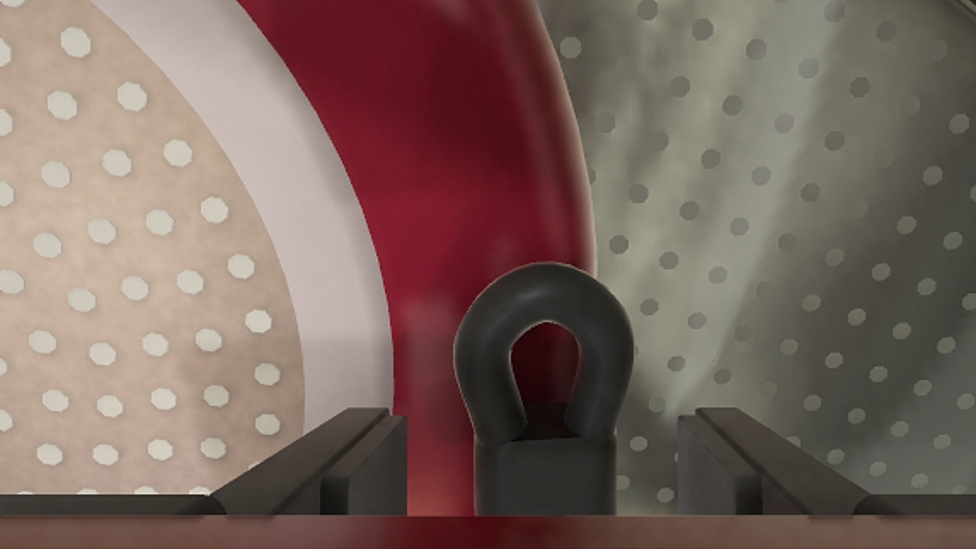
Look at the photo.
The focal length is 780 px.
How far is the fingertip position from the point at x=271, y=345 in centimeters? No need to be exact.

The fingertips are 5 centimeters from the point at x=271, y=345.

What distance is the point at x=205, y=469 from the robot's fingertips in centimeters? No need to be exact.

Around 6 centimeters to the point at x=205, y=469.

